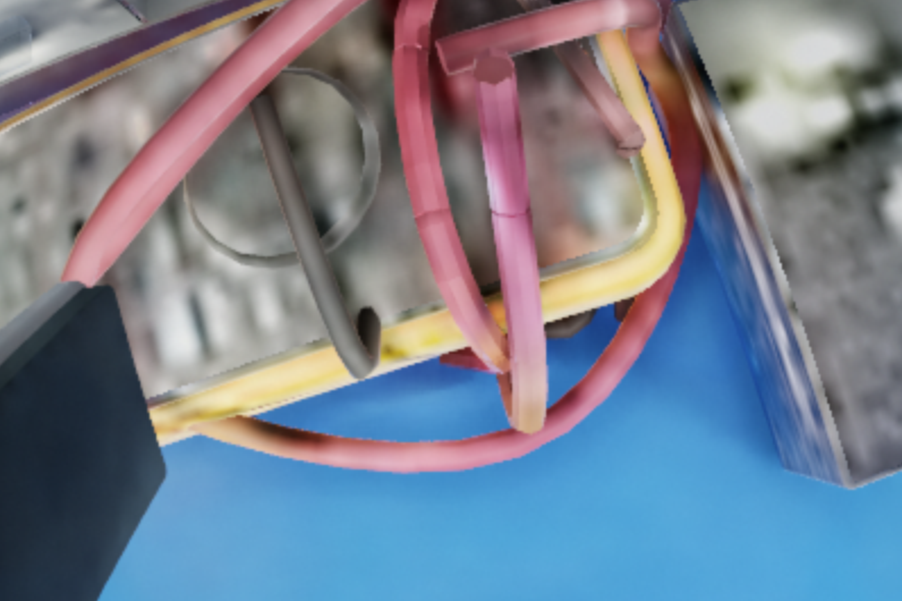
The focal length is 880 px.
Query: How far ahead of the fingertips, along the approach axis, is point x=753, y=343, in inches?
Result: 4.1 inches
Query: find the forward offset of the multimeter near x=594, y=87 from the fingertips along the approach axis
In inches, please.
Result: 3.7 inches
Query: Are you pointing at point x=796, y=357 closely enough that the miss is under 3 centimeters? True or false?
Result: false
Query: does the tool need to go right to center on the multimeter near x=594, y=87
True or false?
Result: true
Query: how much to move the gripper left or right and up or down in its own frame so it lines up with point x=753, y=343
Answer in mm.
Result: right by 51 millimeters, then down by 48 millimeters
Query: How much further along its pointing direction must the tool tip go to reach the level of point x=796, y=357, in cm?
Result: 7.4 centimeters
